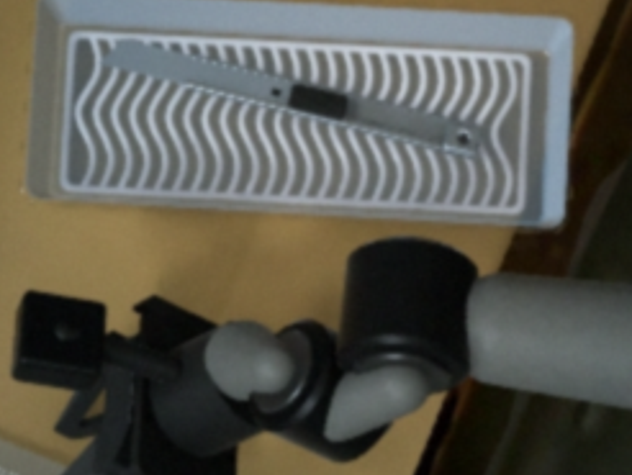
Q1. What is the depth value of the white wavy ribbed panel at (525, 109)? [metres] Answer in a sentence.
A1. In camera coordinates, the white wavy ribbed panel at (525, 109) has a depth of 1.90m.

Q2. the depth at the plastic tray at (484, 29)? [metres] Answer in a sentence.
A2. The distance from the camera to the plastic tray at (484, 29) is 1.88m.

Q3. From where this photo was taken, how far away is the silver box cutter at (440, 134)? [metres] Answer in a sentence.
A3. The scene depth at the silver box cutter at (440, 134) is 1.90m.

